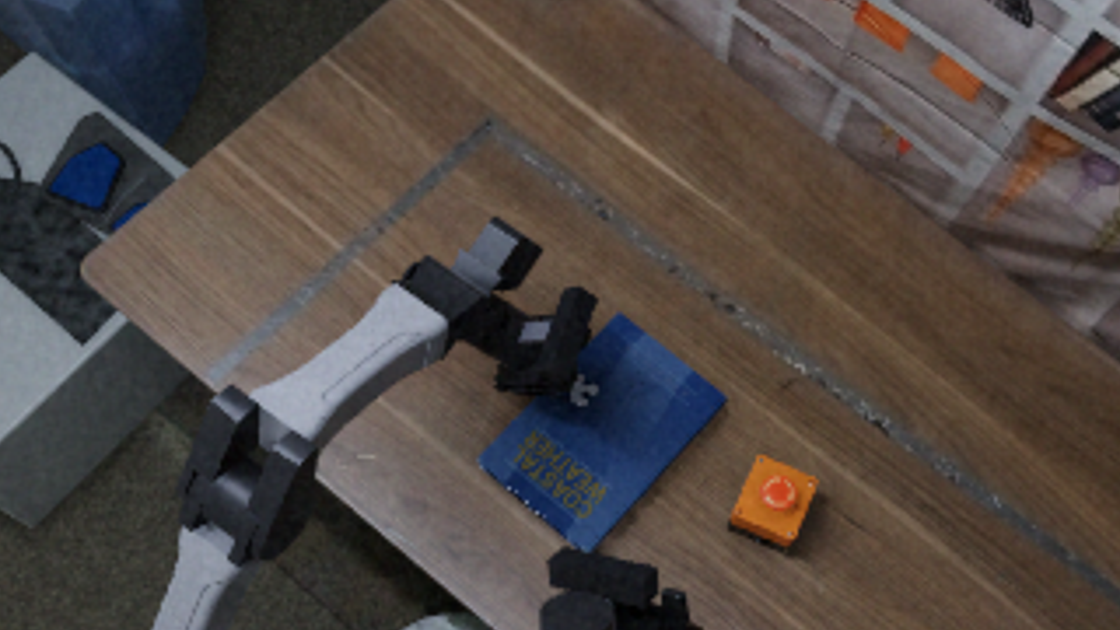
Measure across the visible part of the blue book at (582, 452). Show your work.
Actual size ≈ 24.3 cm
Endpoints: (531, 510), (671, 354)
Size in pixels = √((671 − 531)² + (510 − 354)²) = 210 px
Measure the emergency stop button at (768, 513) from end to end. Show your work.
Actual size ≈ 9.5 cm
Endpoints: (756, 542), (789, 466)
Size in pixels = √((789 − 756)² + (542 − 466)²) = 83 px
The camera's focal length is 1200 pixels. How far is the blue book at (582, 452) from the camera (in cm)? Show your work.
Distance = focal length × actual size ÷ size in pixels = 1200 × 24.3 ÷ 210 = 138.9 cm
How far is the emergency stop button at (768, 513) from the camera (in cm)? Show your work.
Distance = focal length × actual size ÷ size in pixels = 1200 × 9.5 ÷ 83 = 137.3 cm
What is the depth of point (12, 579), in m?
2.077
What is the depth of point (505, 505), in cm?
132.7
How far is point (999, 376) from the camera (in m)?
1.438
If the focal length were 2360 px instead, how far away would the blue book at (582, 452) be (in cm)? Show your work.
Distance = focal length × actual size ÷ size in pixels = 2360 × 24.3 ÷ 210 = 273.1 cm
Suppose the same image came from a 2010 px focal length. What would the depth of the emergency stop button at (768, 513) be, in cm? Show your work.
Distance = focal length × actual size ÷ size in pixels = 2010 × 9.5 ÷ 83 = 230.1 cm
